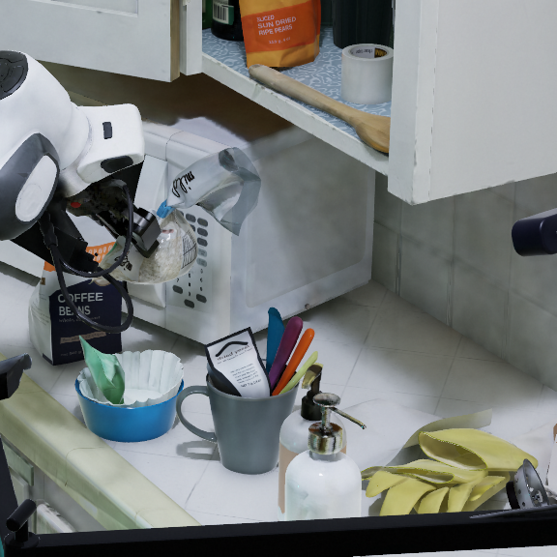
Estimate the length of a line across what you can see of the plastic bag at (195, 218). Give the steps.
True size ≈ 18.3 cm
Opposite edges: (143, 284), (247, 156)
Apparent size = √((247 - 143)² + (284 - 156)²) = 165 px
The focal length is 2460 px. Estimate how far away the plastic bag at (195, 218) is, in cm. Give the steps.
Distance from the camera = focal length · true size / apparent size = 2460 · 18.3 / 165 = 272.8 cm
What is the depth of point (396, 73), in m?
2.387
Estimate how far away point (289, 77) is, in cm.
264.7
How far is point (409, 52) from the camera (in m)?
2.360
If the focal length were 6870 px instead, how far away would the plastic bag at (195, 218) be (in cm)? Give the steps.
Distance from the camera = focal length · true size / apparent size = 6870 · 18.3 / 165 = 761.9 cm
